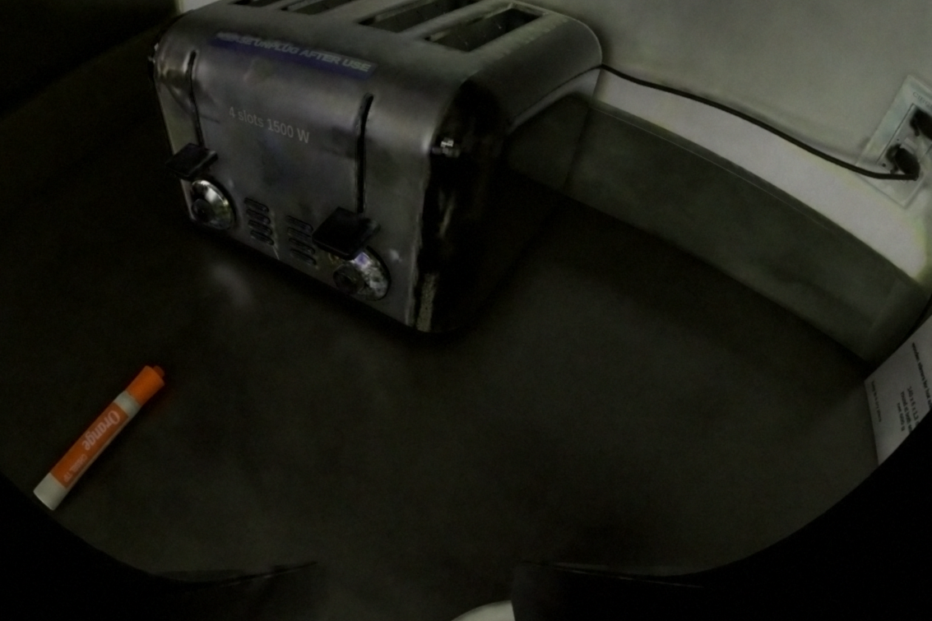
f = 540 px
- horizontal and vertical fingertip correction for the spot at 479,199: Right by 3.7 centimetres / up by 5.5 centimetres
- delta to the toaster at 309,169 (gripper frame): Left by 6.1 centimetres / up by 7.0 centimetres / forward by 25.0 centimetres
- the orange marker at 113,423 left-right relation to gripper: Left
- the spot at 382,385 lateral side relative to the gripper: Left
